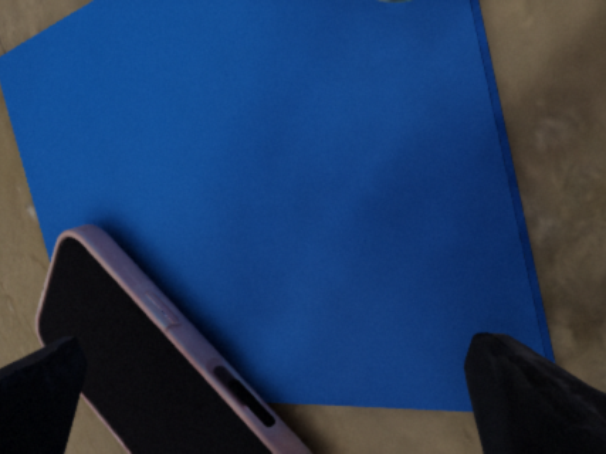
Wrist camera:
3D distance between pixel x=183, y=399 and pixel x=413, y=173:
0.127 metres.
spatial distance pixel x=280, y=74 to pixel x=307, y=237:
0.052 metres.
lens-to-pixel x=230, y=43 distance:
0.210 metres.
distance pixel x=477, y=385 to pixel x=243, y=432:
0.111 metres.
